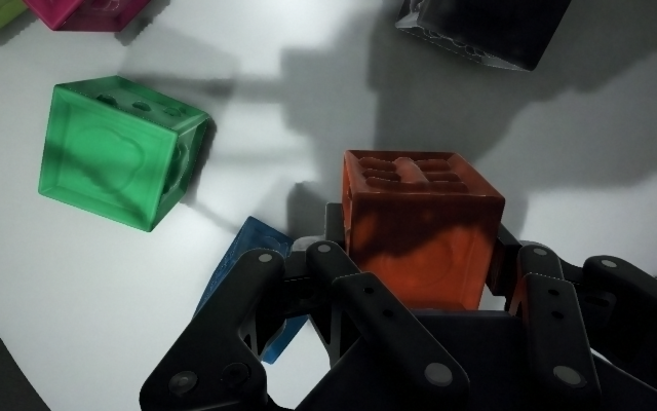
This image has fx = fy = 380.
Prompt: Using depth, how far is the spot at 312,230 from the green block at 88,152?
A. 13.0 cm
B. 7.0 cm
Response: A

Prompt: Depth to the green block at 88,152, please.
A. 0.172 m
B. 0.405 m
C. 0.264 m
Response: A

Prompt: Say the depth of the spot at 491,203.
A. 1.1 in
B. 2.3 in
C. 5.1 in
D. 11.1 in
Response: C

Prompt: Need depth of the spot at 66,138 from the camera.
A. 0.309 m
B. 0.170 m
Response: B

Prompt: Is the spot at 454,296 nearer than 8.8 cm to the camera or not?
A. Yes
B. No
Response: B

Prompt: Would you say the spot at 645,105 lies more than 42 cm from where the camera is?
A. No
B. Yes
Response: A

